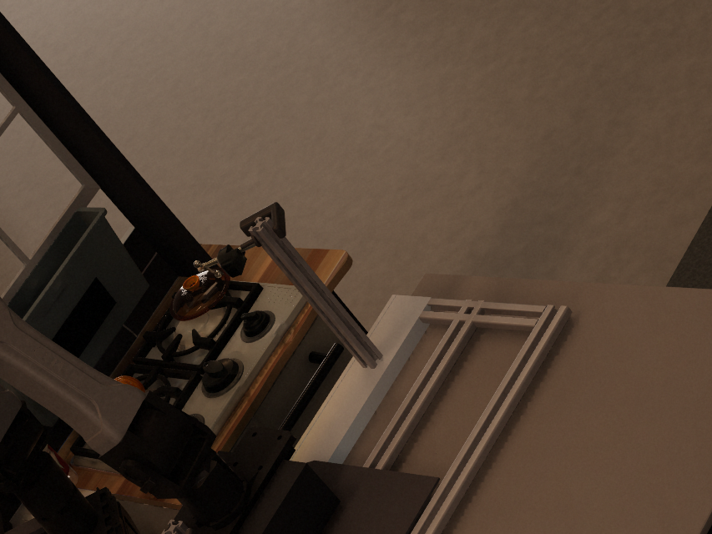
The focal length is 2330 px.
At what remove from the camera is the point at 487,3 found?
4.090 meters

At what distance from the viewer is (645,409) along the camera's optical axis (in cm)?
231.8

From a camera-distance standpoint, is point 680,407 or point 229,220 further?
point 229,220

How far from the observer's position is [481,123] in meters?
3.840

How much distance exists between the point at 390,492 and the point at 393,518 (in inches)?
1.54

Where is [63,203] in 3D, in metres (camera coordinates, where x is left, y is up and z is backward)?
(0.560, 0.122, -4.451)

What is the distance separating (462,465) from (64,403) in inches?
16.22

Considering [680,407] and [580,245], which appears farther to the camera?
[580,245]

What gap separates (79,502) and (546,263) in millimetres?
1114

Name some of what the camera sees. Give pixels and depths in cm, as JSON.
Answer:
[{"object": "knob", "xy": [220, 370], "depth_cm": 271.9}]

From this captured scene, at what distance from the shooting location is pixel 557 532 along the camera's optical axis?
2.266m

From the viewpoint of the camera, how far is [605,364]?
7.870 ft

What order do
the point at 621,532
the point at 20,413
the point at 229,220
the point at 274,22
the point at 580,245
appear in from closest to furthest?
the point at 621,532
the point at 20,413
the point at 580,245
the point at 229,220
the point at 274,22

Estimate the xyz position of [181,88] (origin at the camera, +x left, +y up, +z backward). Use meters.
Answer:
(0.338, 0.346, -4.505)

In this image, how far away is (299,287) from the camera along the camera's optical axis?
8.250ft

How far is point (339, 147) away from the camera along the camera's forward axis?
4.035 m

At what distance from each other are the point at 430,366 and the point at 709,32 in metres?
1.317

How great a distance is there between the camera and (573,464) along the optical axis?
2321mm
